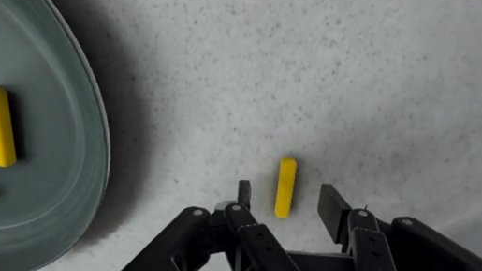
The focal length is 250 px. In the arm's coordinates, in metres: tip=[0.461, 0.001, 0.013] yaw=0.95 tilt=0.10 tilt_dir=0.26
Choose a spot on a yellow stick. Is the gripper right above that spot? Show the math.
Yellow stick: at (285, 191)
Going straight down, the gripper lands at: (273, 169)
Error right in the image ≈ 0.009 m
Error up in the image ≈ -0.013 m
Image right, in the arm's axes = (cos(yaw), sin(yaw)) = (cos(0.95), sin(0.95)) = (0.582, 0.813)
Image up, in the arm's axes = (-sin(yaw), cos(yaw)) = (-0.813, 0.582)
Move = error right × image right + error up × image up = 0.009 × (0.582, 0.813) + (-0.013) × (-0.813, 0.582) = (0.016, 0.000) m
Goal = tip + move = (0.461, 0.001) + (0.016, 0.000) = (0.477, 0.001) m
Distance to move = √(0.016² + 0.000²) = 0.016 m
Lined up (within 0.02 m)? 0.016 < 0.02, so yes
